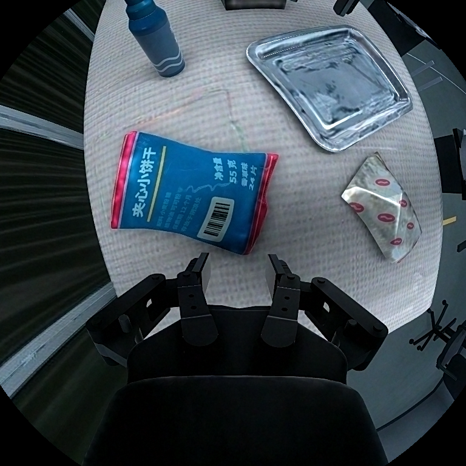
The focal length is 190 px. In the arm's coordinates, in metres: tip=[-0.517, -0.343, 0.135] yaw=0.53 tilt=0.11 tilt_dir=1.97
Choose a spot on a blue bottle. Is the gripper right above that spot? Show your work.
Blue bottle: at (153, 45)
Spot straight below the gripper: (237, 248)
Error right in the image ≈ -0.093 m
Error up in the image ≈ 0.225 m
Image right, in the arm's axes = (cos(yaw), sin(yaw)) = (cos(0.53), sin(0.53)) = (0.863, 0.506)
Image up, in the arm's axes = (-sin(yaw), cos(yaw)) = (-0.506, 0.863)
Move = error right × image right + error up × image up = -0.093 × (0.863, 0.506) + 0.225 × (-0.506, 0.863) = (-0.194, 0.147) m
Target = tip + move = (-0.517, -0.343) + (-0.194, 0.147) = (-0.711, -0.196) m
Length of the move = √((-0.194)² + 0.147²) = 0.243 m
Lined up (within 0.02 m)? 0.243 ≥ 0.02, so no
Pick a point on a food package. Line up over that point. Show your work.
Food package: at (364, 189)
Spot straight below the gripper: (237, 248)
Error right in the image ≈ 0.156 m
Error up in the image ≈ 0.078 m
Image right, in the arm's axes = (cos(yaw), sin(yaw)) = (cos(0.53), sin(0.53)) = (0.863, 0.506)
Image up, in the arm's axes = (-sin(yaw), cos(yaw)) = (-0.506, 0.863)
Move = error right × image right + error up × image up = 0.156 × (0.863, 0.506) + 0.078 × (-0.506, 0.863) = (0.095, 0.146) m
Target = tip + move = (-0.517, -0.343) + (0.095, 0.146) = (-0.422, -0.197) m
Length of the move = √(0.095² + 0.146²) = 0.174 m
Lined up before the move (within 0.02 m)? 0.174 ≥ 0.02, so no
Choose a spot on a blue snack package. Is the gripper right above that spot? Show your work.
Blue snack package: at (145, 192)
Spot straight below the gripper: (237, 248)
Error right in the image ≈ -0.099 m
Error up in the image ≈ 0.061 m
Image right, in the arm's axes = (cos(yaw), sin(yaw)) = (cos(0.53), sin(0.53)) = (0.863, 0.506)
Image up, in the arm's axes = (-sin(yaw), cos(yaw)) = (-0.506, 0.863)
Move = error right × image right + error up × image up = -0.099 × (0.863, 0.506) + 0.061 × (-0.506, 0.863) = (-0.116, 0.003) m
Target = tip + move = (-0.517, -0.343) + (-0.116, 0.003) = (-0.633, -0.340) m
Length of the move = √((-0.116)² + 0.003²) = 0.116 m
Lined up (within 0.02 m)? 0.116 ≥ 0.02, so no
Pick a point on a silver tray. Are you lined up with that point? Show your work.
Silver tray: at (323, 66)
Spot straight below the gripper: (237, 248)
Error right in the image ≈ 0.118 m
Error up in the image ≈ 0.261 m
Image right, in the arm's axes = (cos(yaw), sin(yaw)) = (cos(0.53), sin(0.53)) = (0.863, 0.506)
Image up, in the arm's axes = (-sin(yaw), cos(yaw)) = (-0.506, 0.863)
Move = error right × image right + error up × image up = 0.118 × (0.863, 0.506) + 0.261 × (-0.506, 0.863) = (-0.030, 0.285) m
Target = tip + move = (-0.517, -0.343) + (-0.030, 0.285) = (-0.547, -0.058) m
Length of the move = √((-0.030)² + 0.285²) = 0.287 m
Lined up (within 0.02 m)? 0.287 ≥ 0.02, so no
